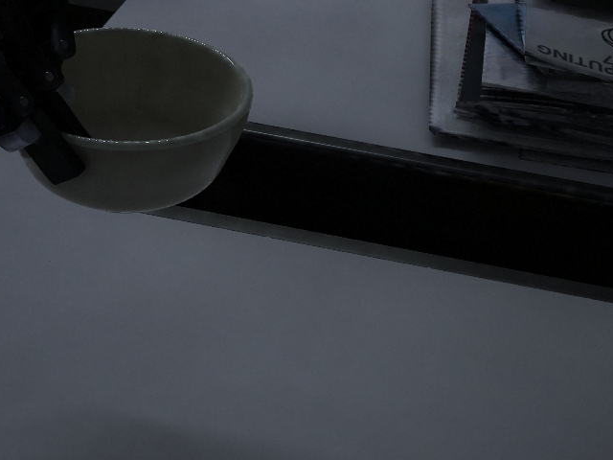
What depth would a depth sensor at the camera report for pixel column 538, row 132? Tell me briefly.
44.6 inches from the camera.
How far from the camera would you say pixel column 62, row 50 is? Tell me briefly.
The camera is 27.3 inches from pixel column 62, row 50.
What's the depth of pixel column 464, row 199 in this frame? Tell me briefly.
43.1 inches.
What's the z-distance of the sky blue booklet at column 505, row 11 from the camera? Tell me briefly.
Depth: 47.2 inches.
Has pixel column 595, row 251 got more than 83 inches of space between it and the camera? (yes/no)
No
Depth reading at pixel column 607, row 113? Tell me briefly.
Somewhere near 42.6 inches.
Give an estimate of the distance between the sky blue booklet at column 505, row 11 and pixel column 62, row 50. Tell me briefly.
approx 23.1 inches
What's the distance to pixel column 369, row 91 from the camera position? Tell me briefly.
Roughly 46.9 inches from the viewpoint.
